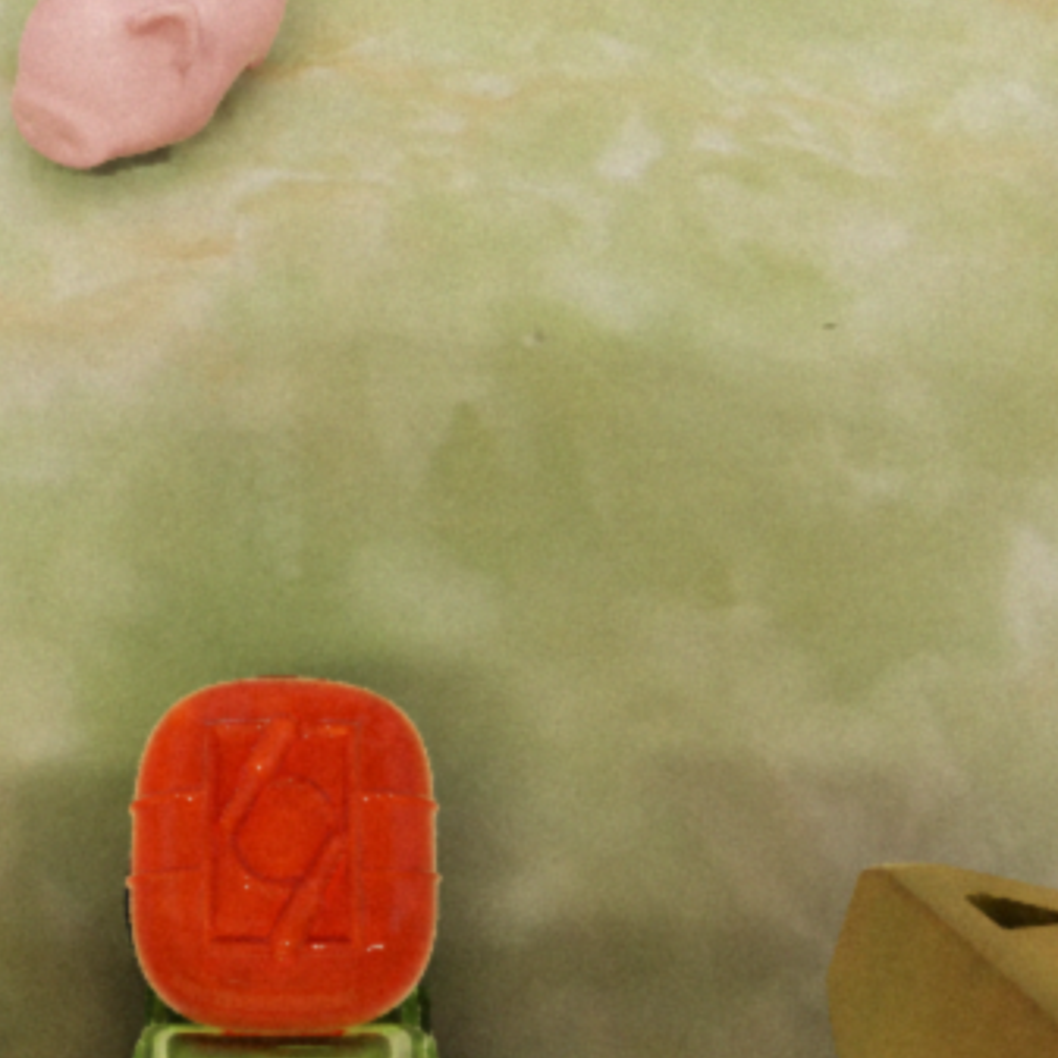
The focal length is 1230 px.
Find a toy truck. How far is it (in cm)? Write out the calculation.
Pixel: (255, 820)
Endpoints: (138, 957), (430, 957)
Size in pixels = 430 - 138 = 292 px
Real size ≈ 2.3 cm
Distance = focal length × real size / size in pixels = 1230 × 2.3 / 292 = 9.7 cm
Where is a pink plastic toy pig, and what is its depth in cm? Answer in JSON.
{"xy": [127, 20], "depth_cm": 15.2}
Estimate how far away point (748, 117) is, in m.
0.18
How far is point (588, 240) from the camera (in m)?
0.17
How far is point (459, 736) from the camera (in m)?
0.14
